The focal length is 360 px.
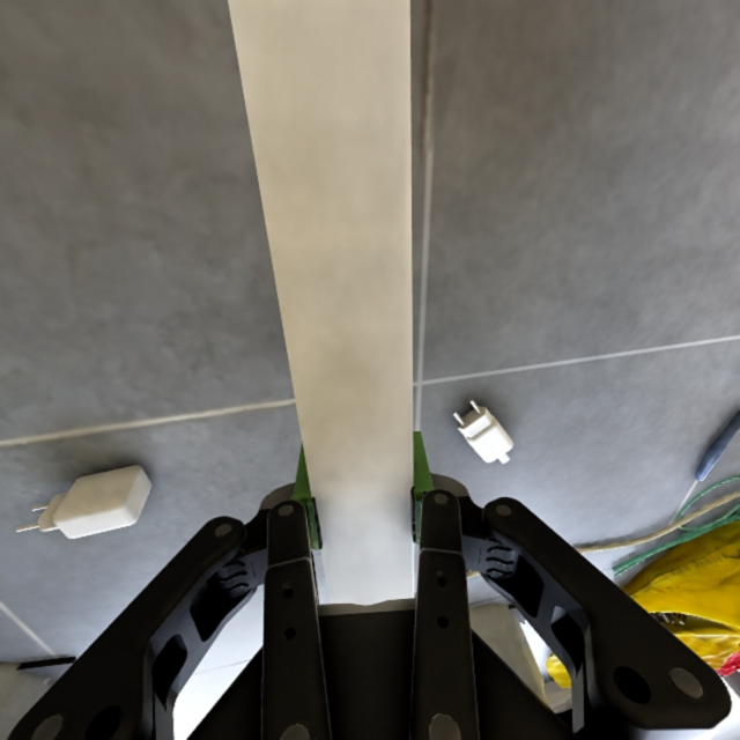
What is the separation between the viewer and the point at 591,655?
7.5 cm

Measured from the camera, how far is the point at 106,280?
0.218 meters

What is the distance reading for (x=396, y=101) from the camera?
3.01 inches

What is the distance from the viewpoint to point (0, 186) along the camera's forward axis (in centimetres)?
18.6

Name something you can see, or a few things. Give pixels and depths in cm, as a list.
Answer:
- white charger (78, 508): 25.1 cm
- blue toothbrush (713, 456): 44.0 cm
- off-white cord (707, 509): 50.7 cm
- white power strip (316, 215): 8.4 cm

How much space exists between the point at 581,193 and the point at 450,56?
0.420 ft

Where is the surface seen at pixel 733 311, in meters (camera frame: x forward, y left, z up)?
(0.341, -0.347, 0.056)

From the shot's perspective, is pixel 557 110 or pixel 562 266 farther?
pixel 562 266

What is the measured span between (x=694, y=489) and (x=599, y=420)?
26.1 centimetres

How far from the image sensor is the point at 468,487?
39.0 centimetres

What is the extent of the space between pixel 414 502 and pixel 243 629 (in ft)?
1.475

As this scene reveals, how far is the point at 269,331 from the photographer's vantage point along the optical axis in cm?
25.5

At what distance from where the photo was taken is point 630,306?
312mm

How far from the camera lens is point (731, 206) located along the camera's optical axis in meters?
0.283

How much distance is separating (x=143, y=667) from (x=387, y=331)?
0.310ft

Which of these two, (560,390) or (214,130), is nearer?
(214,130)

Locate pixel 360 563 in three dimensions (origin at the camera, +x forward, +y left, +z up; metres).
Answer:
(0.136, 0.004, -0.074)
